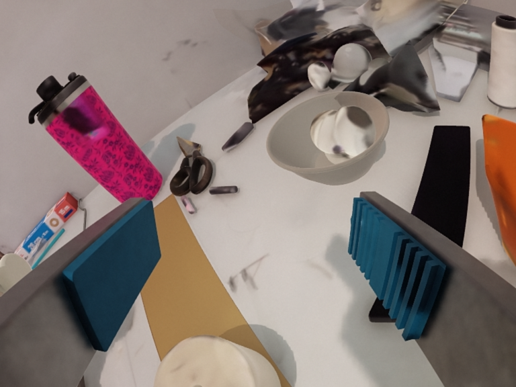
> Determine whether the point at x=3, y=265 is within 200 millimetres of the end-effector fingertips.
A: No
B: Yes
A
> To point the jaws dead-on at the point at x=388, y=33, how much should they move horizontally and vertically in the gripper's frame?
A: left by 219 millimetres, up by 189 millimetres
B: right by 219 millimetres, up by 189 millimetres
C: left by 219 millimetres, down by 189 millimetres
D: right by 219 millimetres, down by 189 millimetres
B
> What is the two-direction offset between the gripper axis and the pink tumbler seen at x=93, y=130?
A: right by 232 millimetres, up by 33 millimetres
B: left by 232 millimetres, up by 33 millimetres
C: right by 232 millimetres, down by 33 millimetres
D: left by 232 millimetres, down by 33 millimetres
B
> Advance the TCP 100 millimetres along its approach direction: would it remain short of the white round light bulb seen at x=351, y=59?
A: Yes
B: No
A
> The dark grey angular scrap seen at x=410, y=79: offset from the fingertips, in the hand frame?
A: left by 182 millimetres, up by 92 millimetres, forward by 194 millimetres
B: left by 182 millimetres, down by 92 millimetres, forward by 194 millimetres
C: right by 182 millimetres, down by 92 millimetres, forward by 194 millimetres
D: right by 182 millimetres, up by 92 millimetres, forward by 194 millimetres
D
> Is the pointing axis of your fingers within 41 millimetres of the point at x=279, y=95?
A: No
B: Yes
A
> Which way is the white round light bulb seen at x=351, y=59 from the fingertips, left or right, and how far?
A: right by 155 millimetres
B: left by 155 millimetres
A
